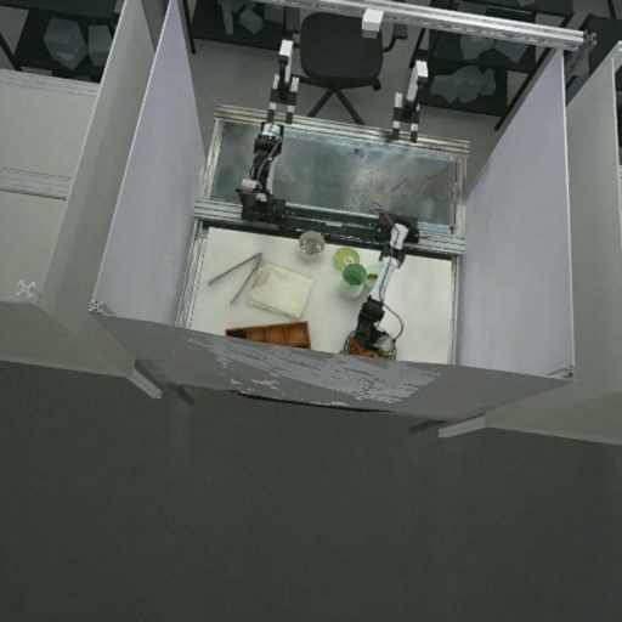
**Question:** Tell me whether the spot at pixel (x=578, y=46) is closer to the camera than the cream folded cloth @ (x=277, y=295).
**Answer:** Yes

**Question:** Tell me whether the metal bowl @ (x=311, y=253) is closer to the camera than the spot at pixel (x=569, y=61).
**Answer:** No

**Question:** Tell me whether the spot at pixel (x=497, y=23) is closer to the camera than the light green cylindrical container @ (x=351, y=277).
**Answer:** Yes

